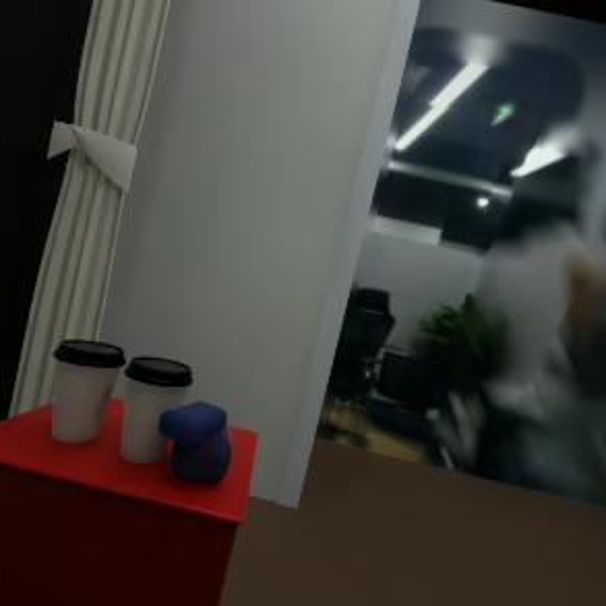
Question: I'm wondering whether the blue container at (x=189, y=425) is less wide than 4.6 in.
a: No
b: Yes
Answer: b: Yes

Question: longest dimension the blue container at (x=189, y=425)
a: 1.2 in
b: 2.1 in
c: 6.5 in
d: 3.7 in
Answer: d: 3.7 in

Question: Depth of the paper cup at (x=149, y=381) from the viewer?
a: 21.0 in
b: 9.1 in
c: 13.9 in
Answer: c: 13.9 in

Question: ok so the curtain tie at (x=63, y=135) and the blue container at (x=189, y=425), which one is further away from the camera in this shot
a: the blue container
b: the curtain tie
Answer: b: the curtain tie

